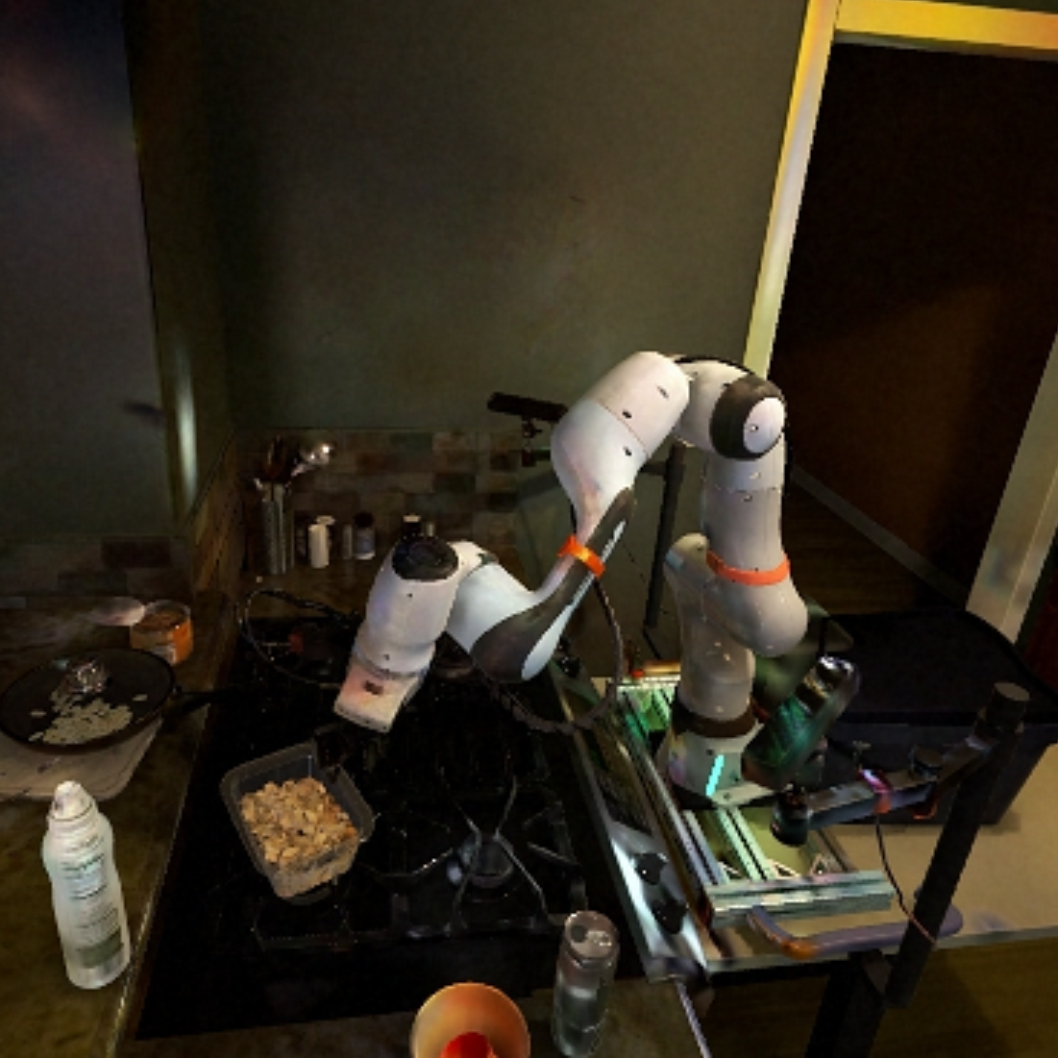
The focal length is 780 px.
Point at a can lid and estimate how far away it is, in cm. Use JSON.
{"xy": [116, 609], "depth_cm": 112.3}
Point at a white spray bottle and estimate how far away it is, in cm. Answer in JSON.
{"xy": [105, 929], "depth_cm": 66.7}
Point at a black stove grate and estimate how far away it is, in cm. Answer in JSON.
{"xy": [370, 785], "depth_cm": 111.4}
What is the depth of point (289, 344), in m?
1.648
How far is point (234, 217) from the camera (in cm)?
153.8
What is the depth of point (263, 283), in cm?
159.3
